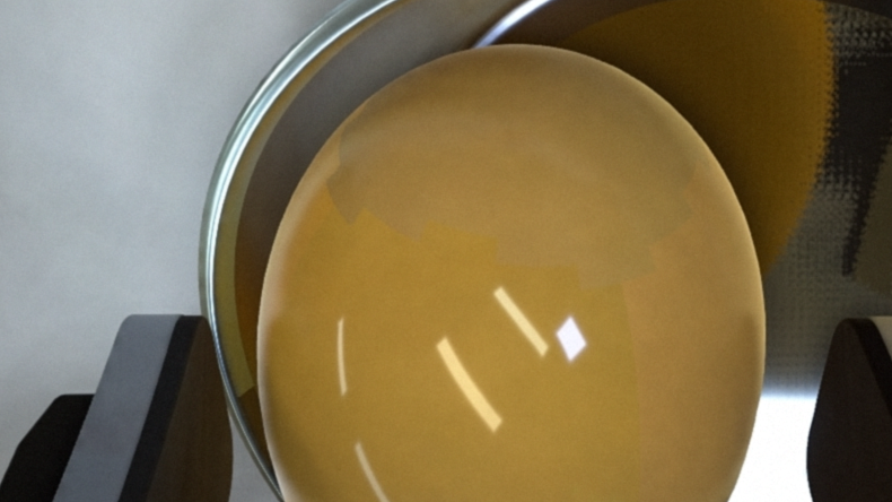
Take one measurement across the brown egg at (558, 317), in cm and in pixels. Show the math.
Actual size ≈ 3.9 cm
Edges: (258, 317), (765, 317)
Apparent size = 765 - 258 = 507 px
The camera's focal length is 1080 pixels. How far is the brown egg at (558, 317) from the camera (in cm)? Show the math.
Distance = focal length × actual size / apparent size = 1080 × 3.9 / 507 = 8.3 cm
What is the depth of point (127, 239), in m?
0.149
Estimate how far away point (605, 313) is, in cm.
7.4
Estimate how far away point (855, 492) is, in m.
0.089
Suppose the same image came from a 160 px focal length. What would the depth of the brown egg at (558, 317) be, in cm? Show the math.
Distance = focal length × actual size / apparent size = 160 × 3.9 / 507 = 1.2 cm
